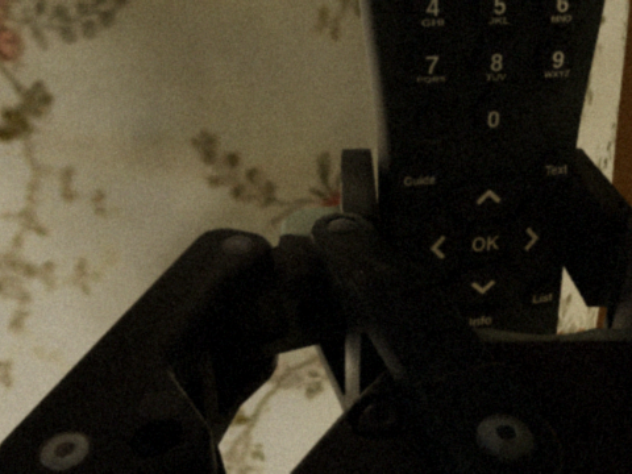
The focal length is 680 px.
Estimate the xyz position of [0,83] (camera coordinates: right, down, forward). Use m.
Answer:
(-0.097, -0.047, 0.216)

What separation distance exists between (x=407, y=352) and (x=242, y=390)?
4.2 cm

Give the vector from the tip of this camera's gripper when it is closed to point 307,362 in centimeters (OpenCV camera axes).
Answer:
(-3.8, 6.1, 8.9)

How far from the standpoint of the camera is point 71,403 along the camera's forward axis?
84mm

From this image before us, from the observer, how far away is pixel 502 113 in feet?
0.434

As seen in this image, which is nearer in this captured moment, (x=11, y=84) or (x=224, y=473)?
(x=224, y=473)

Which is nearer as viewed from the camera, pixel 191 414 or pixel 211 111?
pixel 191 414

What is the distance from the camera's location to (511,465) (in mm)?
68

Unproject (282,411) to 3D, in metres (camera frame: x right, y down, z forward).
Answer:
(-0.013, 0.068, 0.265)

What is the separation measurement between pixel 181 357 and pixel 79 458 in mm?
21

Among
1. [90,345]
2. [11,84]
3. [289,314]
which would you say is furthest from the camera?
[90,345]

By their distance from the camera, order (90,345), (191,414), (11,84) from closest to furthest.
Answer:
(191,414)
(11,84)
(90,345)

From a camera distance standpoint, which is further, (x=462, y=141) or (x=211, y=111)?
(x=211, y=111)

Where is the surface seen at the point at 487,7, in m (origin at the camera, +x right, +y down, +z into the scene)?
(0.032, -0.043, 0.124)

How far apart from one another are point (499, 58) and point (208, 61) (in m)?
0.117

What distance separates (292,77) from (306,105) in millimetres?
10

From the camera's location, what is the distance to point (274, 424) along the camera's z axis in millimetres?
267

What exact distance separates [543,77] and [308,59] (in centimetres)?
10.7

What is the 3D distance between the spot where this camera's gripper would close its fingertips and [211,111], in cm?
9.3

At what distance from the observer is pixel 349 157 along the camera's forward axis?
0.154 meters

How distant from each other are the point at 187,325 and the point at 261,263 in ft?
0.066

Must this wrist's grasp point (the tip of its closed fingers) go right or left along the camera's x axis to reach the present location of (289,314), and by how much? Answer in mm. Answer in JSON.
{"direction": "left", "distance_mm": 39}

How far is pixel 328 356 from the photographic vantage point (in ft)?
0.410

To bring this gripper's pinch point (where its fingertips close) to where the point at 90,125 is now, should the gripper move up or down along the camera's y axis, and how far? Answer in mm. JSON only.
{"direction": "up", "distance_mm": 22}

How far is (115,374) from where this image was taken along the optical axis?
88mm

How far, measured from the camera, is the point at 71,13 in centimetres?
21.2

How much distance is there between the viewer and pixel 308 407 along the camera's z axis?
10.43 inches
